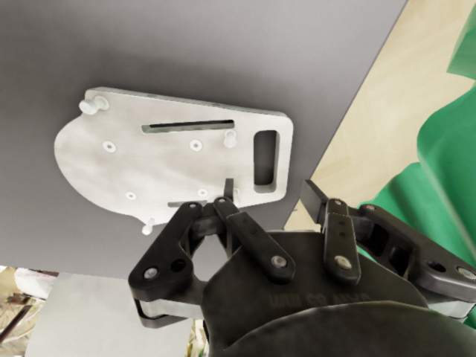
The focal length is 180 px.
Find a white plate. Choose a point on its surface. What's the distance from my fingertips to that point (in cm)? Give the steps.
Where the fingertips would meet: pixel (266, 186), depth ≈ 17.0 cm
White plate: pixel (107, 139), depth ≈ 20.1 cm
Ahead = object depth - fingertip depth = 20.1 - 17.0 = 3.1 cm
Right of the fingertips ≈ -17.2 cm
Down from the fingertips ≈ -5.1 cm
Total distance = √(ahead² + right² + down²) = √(3.1² + (-17.2)² + (-5.1)²) = 18.2 cm
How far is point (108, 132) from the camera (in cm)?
19.7
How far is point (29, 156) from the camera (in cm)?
23.5
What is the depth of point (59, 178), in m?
0.253
